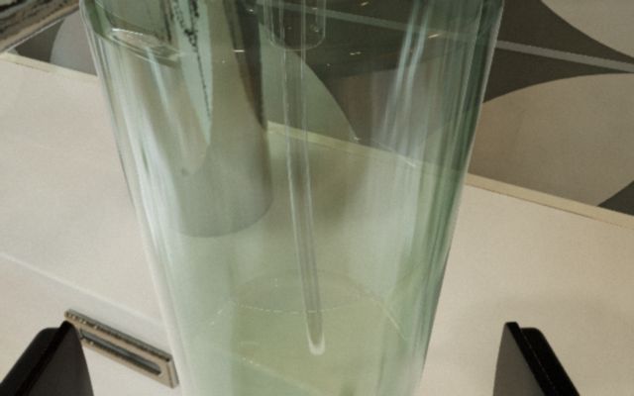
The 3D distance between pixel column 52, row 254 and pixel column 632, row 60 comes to 221 millimetres.
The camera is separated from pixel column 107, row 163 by 250 millimetres.
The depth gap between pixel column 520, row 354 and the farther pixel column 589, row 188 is 121 millimetres.
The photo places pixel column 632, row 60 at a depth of 186 millimetres.
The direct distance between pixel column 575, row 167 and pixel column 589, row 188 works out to 11 millimetres.
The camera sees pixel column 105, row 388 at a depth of 230 millimetres.
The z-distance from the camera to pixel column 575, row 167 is 217 millimetres.
